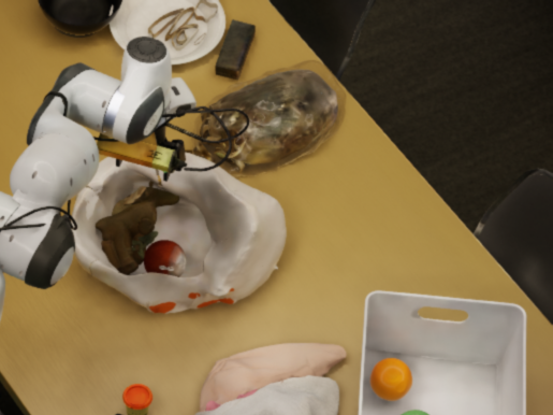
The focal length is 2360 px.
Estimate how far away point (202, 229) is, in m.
4.437
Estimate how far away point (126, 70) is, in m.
4.003
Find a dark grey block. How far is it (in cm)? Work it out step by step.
Location: (230, 51)
Edge pixels: (222, 45), (247, 54)
Span in pixels = √((247 - 222)² + (54 - 45)²) = 27 px
Real span ≈ 5.4 cm
Depth = focal length · real span / span in pixels = 2360 · 5.4 / 27 = 472.0 cm
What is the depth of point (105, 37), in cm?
470.3
